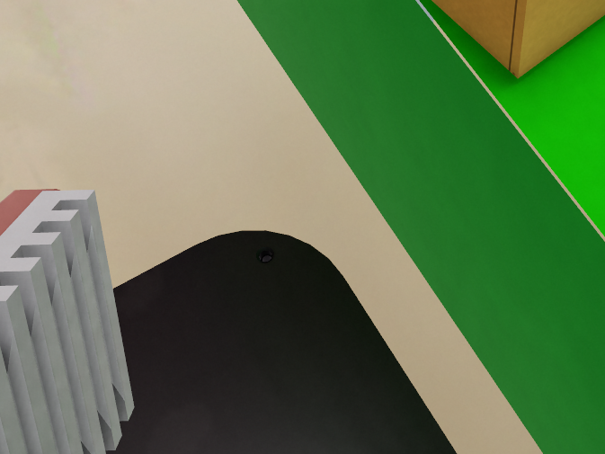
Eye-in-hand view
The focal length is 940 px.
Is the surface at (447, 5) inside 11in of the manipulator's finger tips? yes
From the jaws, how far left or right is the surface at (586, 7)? About 1.6in right.
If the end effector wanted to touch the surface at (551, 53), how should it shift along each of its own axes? Go 1.4in right, 0.5in down and 5.4in forward.
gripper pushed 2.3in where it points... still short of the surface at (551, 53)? yes
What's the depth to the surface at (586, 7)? Looks like 8.0in.
